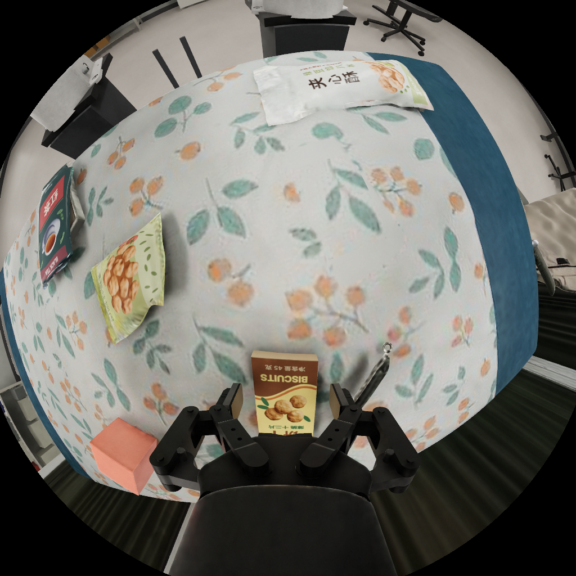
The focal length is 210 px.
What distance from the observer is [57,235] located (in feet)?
0.503

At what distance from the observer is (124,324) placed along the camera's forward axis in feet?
0.531

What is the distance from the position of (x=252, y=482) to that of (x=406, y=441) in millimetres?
82

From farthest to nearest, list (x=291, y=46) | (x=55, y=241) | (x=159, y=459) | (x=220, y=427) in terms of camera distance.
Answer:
(x=291, y=46) > (x=55, y=241) > (x=220, y=427) > (x=159, y=459)

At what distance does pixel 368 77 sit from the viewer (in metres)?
0.145

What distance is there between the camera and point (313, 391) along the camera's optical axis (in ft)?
0.573

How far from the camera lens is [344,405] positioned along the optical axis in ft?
0.429

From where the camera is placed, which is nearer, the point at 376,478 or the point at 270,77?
the point at 376,478

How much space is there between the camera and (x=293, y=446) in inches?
3.63

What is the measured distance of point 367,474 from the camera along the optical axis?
0.224ft

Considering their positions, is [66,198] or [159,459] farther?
[66,198]

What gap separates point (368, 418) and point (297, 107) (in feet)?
0.934

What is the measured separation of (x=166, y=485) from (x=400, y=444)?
12.6 cm

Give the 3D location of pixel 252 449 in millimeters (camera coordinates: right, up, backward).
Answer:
(-17, -77, -81)

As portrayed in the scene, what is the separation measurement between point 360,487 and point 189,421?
0.340ft

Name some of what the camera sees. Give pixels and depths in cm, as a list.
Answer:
- green yellow snack bag (132,263): 15.3 cm
- orange red cube (111,453): 13.5 cm
- white snack bag (342,83): 15.2 cm
- silver ladle (381,365): 15.8 cm

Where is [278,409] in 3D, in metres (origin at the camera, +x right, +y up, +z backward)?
(-0.009, -0.112, -0.176)

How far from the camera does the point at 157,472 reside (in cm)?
6.4
